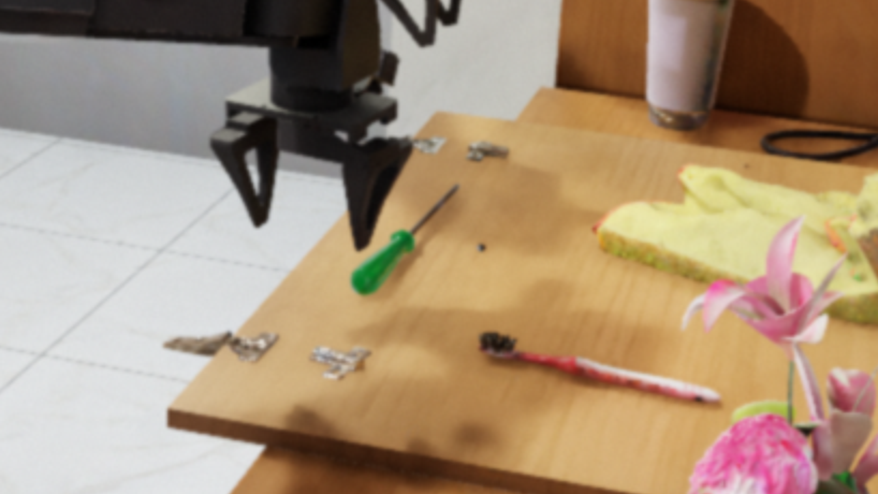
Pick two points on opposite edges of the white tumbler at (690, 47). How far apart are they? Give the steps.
Real size: about 8.2 cm
Opposite edges: (648, 46), (725, 48)
Size in pixels = sqrt((725 - 648)^2 + (48 - 46)^2) = 77 px
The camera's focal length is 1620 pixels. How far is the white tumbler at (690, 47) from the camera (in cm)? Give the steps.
Depth = focal length * real size / size in pixels = 1620 * 8.2 / 77 = 172.5 cm
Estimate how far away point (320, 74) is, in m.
1.06
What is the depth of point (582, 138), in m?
1.63
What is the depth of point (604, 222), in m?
1.37
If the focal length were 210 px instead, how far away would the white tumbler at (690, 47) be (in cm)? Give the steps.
Depth = focal length * real size / size in pixels = 210 * 8.2 / 77 = 22.4 cm
